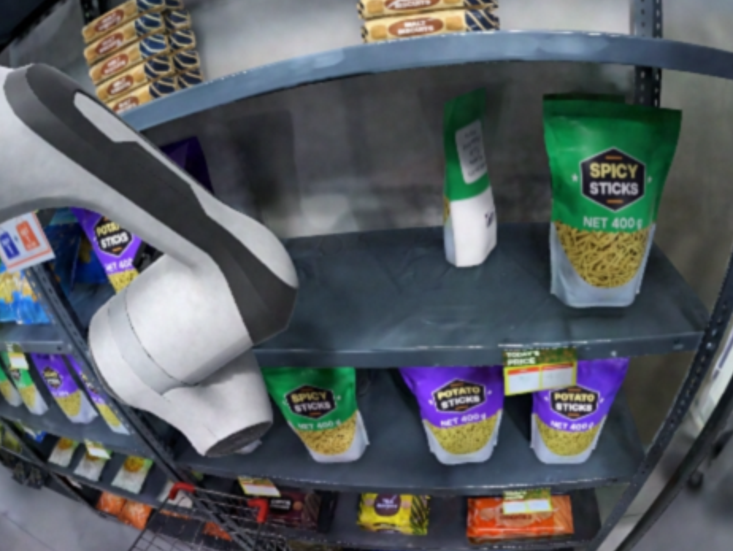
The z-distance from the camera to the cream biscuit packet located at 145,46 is 22.7 inches.
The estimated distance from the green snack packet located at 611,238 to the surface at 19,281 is 52.0 inches.
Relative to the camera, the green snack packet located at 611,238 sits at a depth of 17.8 inches.
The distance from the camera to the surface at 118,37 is 22.1 inches.
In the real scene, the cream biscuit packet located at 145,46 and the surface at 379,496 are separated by 46.3 inches, point to point.
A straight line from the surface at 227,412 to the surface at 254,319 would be 3.8 inches long.
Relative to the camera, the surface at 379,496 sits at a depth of 38.8 inches.
